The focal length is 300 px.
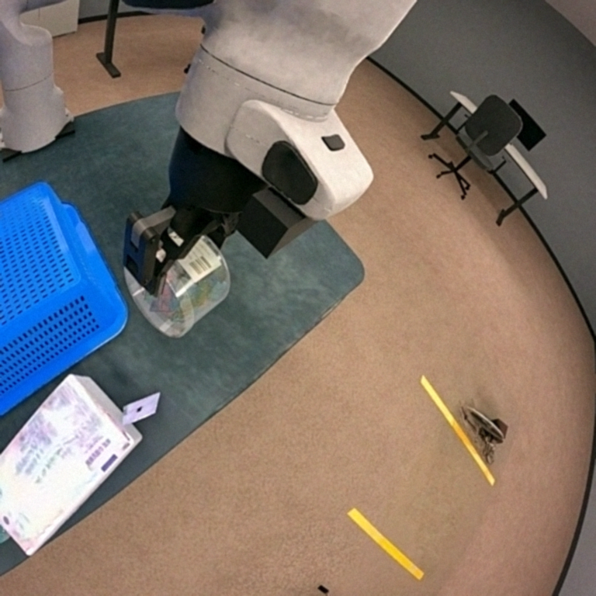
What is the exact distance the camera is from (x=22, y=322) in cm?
22.2

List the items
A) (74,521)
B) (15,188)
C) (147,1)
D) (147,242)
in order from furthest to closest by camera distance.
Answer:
(15,188) > (74,521) > (147,242) > (147,1)

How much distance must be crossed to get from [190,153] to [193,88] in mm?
40

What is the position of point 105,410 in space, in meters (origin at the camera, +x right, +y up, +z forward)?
(-0.192, -0.111, 0.242)

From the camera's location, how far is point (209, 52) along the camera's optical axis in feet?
0.36

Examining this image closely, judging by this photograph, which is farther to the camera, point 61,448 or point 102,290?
point 102,290

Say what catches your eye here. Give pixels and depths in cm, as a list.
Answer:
- blue basket (102,299): 31.6 cm

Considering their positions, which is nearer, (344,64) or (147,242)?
(344,64)

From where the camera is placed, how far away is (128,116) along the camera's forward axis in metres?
0.52

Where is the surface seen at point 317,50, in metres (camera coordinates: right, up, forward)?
(0.009, 0.110, 0.102)

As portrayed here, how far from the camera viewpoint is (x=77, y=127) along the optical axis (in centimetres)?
45.3

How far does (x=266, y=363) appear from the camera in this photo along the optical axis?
42.5 centimetres

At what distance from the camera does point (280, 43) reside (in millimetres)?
98

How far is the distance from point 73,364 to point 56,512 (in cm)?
19.1

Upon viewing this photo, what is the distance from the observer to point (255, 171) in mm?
143

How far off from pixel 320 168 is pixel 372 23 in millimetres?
76

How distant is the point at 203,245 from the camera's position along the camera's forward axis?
0.938 ft

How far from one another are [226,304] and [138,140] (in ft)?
1.33
